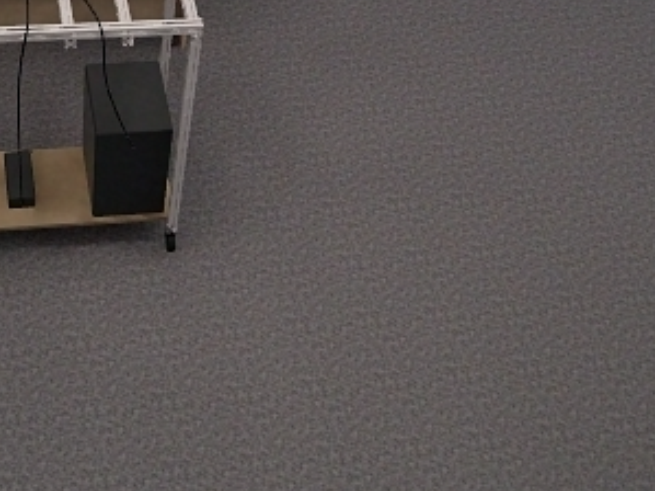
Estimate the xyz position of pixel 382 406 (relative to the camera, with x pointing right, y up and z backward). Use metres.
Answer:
(0.112, -0.337, -2.375)

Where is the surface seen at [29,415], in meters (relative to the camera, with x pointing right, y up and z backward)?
(-0.598, -0.341, -2.194)

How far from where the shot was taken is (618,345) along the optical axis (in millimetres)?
2599

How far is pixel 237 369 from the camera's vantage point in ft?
7.749

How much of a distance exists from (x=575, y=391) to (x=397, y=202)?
23.76 inches

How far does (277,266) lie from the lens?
2556 mm

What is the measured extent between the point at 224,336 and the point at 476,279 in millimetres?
612

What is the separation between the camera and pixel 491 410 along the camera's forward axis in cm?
242.2

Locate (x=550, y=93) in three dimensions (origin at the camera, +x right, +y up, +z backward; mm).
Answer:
(571, 392, -3088)

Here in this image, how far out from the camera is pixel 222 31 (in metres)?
3.016

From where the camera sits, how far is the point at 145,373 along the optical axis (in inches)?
90.94

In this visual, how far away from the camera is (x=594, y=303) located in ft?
8.733

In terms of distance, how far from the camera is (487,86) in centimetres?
306.1

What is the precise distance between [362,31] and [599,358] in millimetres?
1106

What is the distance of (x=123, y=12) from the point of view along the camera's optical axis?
206.9cm
